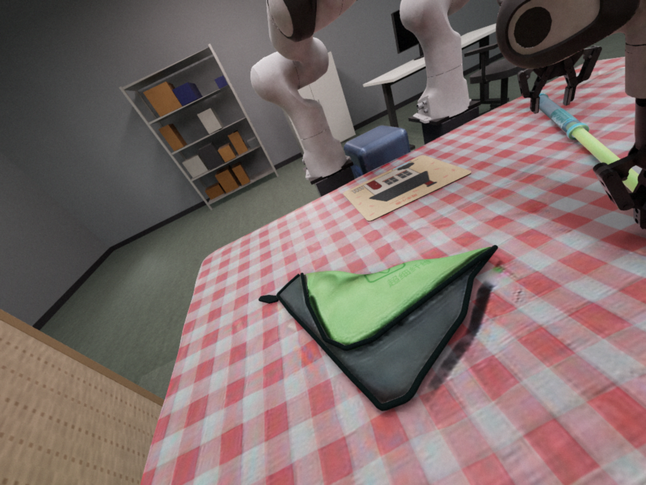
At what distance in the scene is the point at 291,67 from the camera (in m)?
0.699

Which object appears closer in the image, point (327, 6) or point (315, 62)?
point (327, 6)

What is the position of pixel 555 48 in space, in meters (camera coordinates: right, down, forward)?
(0.219, -0.183, 0.226)

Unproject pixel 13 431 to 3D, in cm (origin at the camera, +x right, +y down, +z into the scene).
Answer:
(-55.1, 33.7, 42.8)

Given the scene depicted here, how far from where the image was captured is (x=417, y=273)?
0.352m

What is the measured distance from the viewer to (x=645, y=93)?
21.5 cm

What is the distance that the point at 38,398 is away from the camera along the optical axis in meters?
0.505

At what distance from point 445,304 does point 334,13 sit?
0.537 m

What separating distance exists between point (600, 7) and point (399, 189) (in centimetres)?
41.6

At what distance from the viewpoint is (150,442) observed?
0.680m

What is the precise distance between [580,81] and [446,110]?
0.359 metres

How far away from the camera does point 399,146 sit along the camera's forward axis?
913 mm

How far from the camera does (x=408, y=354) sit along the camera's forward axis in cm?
28.2

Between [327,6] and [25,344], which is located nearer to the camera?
[327,6]

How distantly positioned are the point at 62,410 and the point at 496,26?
1.011 m

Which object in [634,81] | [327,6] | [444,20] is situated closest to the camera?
[634,81]

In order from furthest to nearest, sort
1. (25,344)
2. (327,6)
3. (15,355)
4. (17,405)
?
(25,344), (15,355), (17,405), (327,6)

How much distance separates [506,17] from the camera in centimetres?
24.2

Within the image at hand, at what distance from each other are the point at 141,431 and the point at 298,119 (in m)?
1.035

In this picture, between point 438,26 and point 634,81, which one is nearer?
point 634,81

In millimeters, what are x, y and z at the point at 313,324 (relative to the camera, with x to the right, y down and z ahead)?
(-15, 128, 373)

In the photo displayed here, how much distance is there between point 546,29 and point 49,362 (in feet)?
3.491

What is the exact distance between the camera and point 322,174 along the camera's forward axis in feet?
2.862
